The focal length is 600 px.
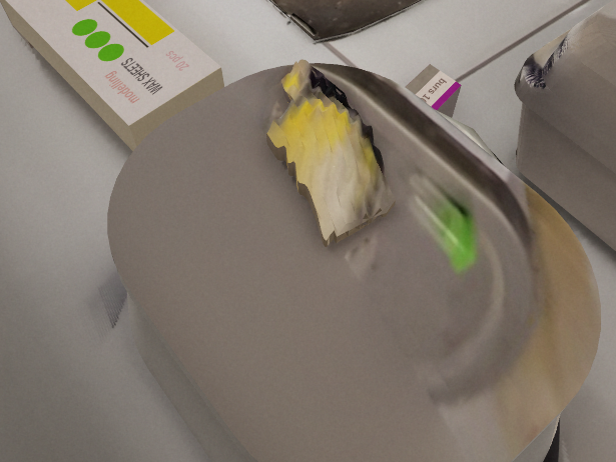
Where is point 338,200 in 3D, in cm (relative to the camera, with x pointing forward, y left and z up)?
(23.9, -1.2, 1.2)

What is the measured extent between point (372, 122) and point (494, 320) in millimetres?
104

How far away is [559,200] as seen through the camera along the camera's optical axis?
0.357 meters

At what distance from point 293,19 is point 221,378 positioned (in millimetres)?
317

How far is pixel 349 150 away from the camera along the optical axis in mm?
252

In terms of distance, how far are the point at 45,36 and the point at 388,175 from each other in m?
0.238

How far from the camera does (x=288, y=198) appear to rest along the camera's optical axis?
0.249 meters

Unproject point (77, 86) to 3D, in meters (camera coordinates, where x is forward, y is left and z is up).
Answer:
(0.366, 0.140, 0.088)

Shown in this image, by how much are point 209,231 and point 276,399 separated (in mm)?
73

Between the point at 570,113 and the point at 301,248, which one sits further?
the point at 570,113

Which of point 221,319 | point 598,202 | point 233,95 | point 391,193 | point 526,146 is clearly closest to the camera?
point 221,319

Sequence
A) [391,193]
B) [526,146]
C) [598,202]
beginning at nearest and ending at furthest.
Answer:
[391,193], [598,202], [526,146]

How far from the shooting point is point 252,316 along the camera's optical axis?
0.221 m

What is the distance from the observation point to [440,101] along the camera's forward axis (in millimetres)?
361

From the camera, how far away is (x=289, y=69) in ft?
0.953

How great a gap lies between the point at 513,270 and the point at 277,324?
93mm

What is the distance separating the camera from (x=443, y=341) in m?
0.216

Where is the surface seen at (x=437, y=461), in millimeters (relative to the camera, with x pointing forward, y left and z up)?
(195, -42, -75)

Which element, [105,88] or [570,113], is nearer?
[570,113]

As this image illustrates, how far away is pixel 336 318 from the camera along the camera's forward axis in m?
0.221

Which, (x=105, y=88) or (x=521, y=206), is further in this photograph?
(x=105, y=88)

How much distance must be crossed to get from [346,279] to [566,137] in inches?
6.47

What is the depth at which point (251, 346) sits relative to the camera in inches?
8.48
